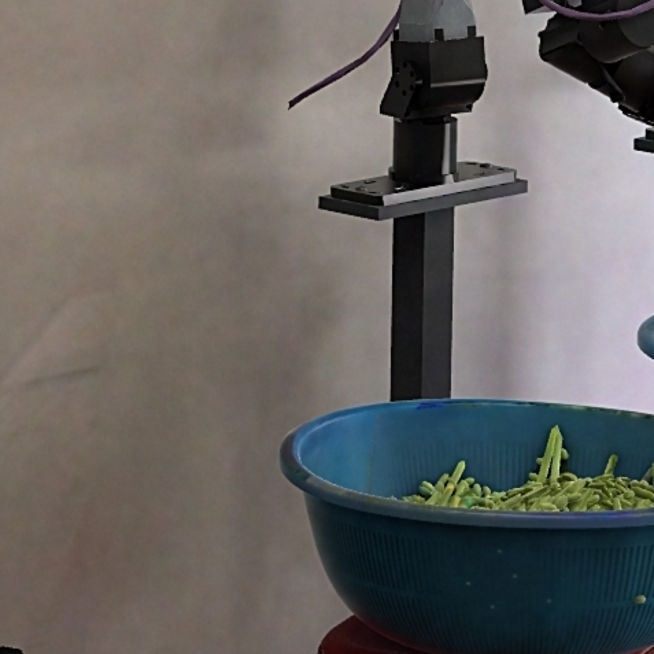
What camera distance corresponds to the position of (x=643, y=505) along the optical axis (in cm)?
405.2

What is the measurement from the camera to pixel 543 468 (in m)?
4.24

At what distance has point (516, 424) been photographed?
4272 mm

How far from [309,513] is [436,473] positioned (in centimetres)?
24.2

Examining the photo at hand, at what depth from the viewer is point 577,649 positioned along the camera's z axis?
156.12 inches

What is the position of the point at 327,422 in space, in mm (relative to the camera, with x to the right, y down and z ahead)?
(0, 85, 4173)

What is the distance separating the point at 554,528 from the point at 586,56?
1.956 feet

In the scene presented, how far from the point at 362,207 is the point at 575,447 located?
36.3cm

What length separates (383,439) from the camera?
4.23 meters

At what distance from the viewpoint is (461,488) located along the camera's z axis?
4.24m

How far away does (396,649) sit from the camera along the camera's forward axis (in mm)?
4048

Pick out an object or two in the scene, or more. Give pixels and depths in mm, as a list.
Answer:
- large blue basket [525,577]: 3912 mm

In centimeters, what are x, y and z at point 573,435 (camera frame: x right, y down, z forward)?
(22.3, 9.8, 426.4)

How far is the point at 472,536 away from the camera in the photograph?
390.1 centimetres
